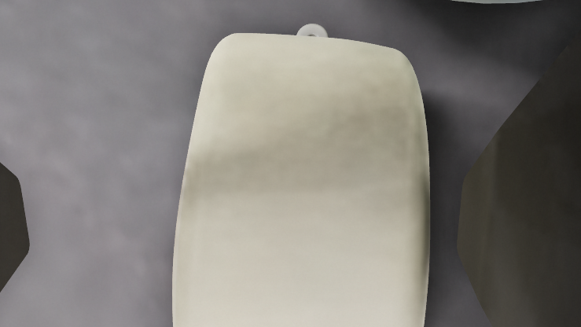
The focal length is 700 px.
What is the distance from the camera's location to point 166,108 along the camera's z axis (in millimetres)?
140

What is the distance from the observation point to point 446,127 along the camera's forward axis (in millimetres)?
138

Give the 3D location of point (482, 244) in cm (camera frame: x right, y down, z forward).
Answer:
(2.4, 1.0, 9.0)

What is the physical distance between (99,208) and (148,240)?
0.038ft

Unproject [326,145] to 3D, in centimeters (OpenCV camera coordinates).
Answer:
(0.5, -0.2, 9.5)

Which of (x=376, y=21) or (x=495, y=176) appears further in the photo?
(x=376, y=21)

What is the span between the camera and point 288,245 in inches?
3.59

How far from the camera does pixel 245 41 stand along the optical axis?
10.9 cm

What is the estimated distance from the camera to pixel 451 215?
13.5cm

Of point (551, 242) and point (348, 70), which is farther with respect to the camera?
point (348, 70)

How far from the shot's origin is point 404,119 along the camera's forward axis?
0.320 feet

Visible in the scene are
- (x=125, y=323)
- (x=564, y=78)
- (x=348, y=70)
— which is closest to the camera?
(x=564, y=78)

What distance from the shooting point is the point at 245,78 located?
10.1cm

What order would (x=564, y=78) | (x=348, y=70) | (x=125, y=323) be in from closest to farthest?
(x=564, y=78) < (x=348, y=70) < (x=125, y=323)

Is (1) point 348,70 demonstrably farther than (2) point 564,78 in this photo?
Yes

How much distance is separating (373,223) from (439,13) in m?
0.06

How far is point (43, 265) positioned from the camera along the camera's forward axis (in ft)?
0.45

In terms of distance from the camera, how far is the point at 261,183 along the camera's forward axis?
93 mm

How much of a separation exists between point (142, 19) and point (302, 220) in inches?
2.75

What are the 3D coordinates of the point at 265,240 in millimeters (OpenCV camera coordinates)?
(-3, 10, 91)

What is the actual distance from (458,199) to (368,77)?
4.5 cm

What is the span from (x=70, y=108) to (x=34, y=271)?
0.03 metres
